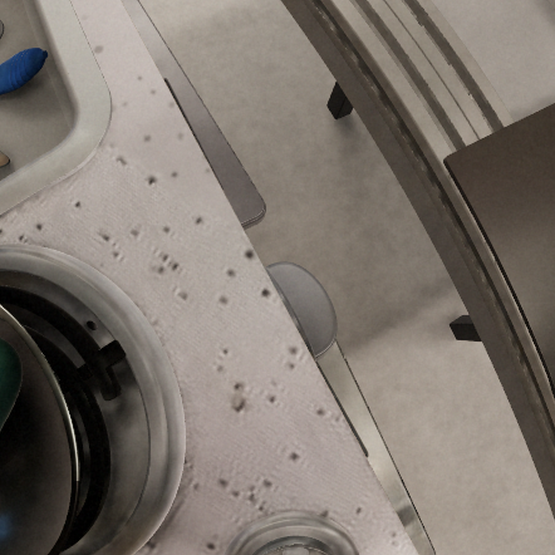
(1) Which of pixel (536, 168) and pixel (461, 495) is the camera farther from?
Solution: pixel (461, 495)
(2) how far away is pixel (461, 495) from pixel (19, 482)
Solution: 84.4 centimeters
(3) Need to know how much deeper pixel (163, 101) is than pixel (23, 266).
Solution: 2.2 centimeters
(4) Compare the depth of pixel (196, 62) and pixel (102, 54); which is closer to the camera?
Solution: pixel (102, 54)
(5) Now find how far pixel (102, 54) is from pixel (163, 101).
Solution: 3.8 centimeters
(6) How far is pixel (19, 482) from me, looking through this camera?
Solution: 12.9 centimeters
